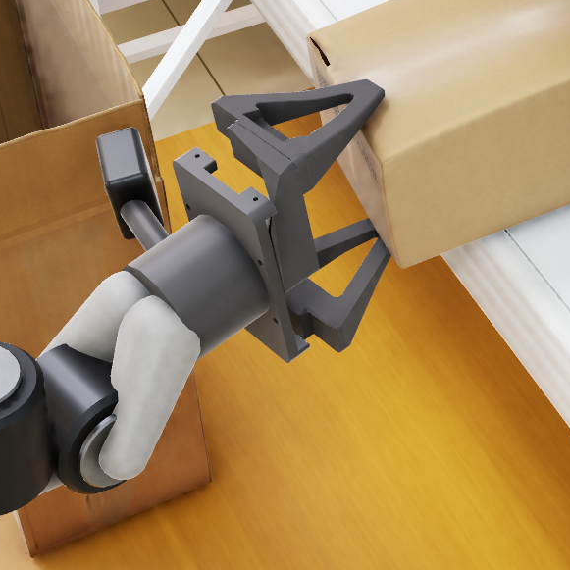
the surface at 287,569 further from lens than the surface at 334,335
Answer: Yes.
Distance from camera: which is greater, the surface at 518,405 or the surface at 255,112?
Answer: surface at 518,405
I'd like the distance from the camera to the surface at 259,348. [metres]
Answer: 1.218
